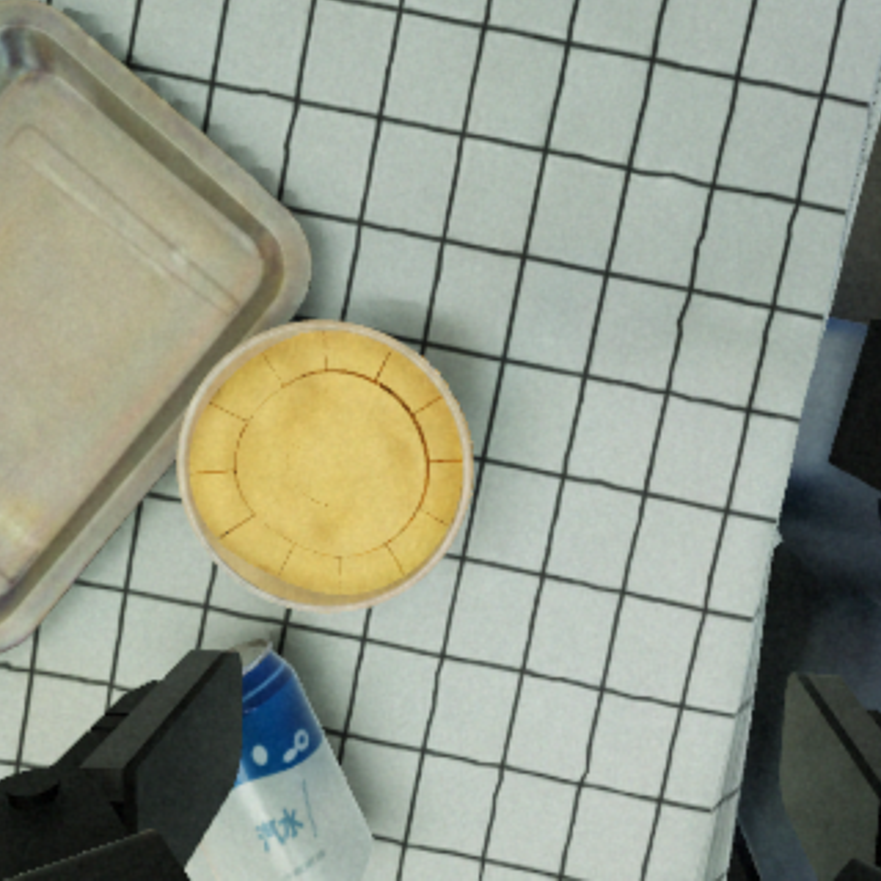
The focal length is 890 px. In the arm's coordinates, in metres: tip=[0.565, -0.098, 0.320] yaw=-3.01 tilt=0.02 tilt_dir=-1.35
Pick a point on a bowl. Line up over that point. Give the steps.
Bowl: pixel (306, 598)
Going straight down, the gripper lands at: (528, 447)
Gap right in the picture ≈ -0.087 m
Gap up in the picture ≈ -0.057 m
Picture right, in the arm's axes = (cos(yaw), sin(yaw)) = (cos(-3.01), sin(-3.01)) = (-0.991, -0.131)
Picture up, in the arm's axes = (-sin(yaw), cos(yaw)) = (0.131, -0.991)
Move = gap right × picture right + gap up × picture up = -0.087 × (-0.991, -0.131) + (-0.057) × (0.131, -0.991) = (0.079, 0.068) m
New position = tip + move = (0.565, -0.098) + (0.079, 0.068) = (0.644, -0.030) m
Distance to move = √(0.079² + 0.068²) = 0.104 m
Lined up already (within 0.02 m)? 0.104 ≥ 0.02, so no
